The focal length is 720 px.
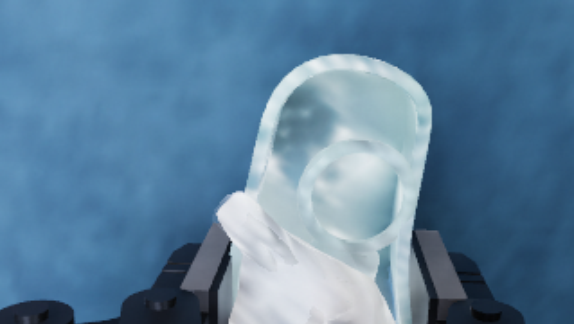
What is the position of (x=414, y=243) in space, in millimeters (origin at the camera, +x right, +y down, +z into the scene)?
(26, 17, 144)

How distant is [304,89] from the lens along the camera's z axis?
130mm

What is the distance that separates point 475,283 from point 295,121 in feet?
0.152

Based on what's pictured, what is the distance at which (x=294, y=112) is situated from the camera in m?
0.133

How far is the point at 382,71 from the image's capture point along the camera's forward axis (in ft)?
0.378

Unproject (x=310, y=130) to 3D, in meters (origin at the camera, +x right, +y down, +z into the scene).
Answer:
(0.004, -0.006, 0.134)

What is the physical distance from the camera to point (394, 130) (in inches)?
5.19

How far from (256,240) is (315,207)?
0.020m

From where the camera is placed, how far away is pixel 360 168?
5.37 inches

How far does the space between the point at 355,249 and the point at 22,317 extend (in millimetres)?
58

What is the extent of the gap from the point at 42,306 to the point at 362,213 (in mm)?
62

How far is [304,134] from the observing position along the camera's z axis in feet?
0.441

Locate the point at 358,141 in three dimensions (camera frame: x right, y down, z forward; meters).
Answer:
(0.012, -0.004, 0.122)

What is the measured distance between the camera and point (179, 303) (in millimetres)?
115

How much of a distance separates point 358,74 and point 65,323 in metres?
0.063

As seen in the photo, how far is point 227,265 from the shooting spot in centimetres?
13.2

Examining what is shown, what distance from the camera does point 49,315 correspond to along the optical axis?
110 mm
